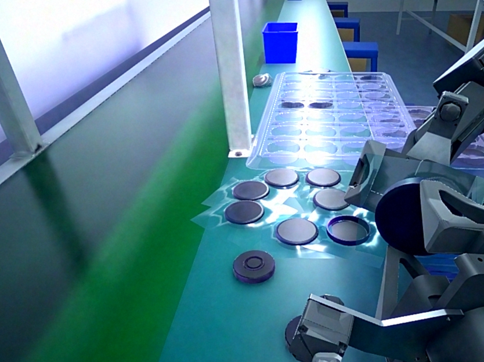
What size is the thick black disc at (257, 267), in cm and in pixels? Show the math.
Actual size ≈ 5.4 cm
Endpoints: (233, 267), (274, 267)
Size in pixels = 274 − 233 = 41 px
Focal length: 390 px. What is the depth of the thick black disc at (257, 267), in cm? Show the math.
Distance from the camera = focal length × actual size ÷ size in pixels = 390 × 5.4 ÷ 41 = 51.4 cm
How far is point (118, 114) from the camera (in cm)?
98.9
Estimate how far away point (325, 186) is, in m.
0.662
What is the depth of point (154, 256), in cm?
53.6
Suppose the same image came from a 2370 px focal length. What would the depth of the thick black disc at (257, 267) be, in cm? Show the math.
Distance from the camera = focal length × actual size ÷ size in pixels = 2370 × 5.4 ÷ 41 = 312.1 cm
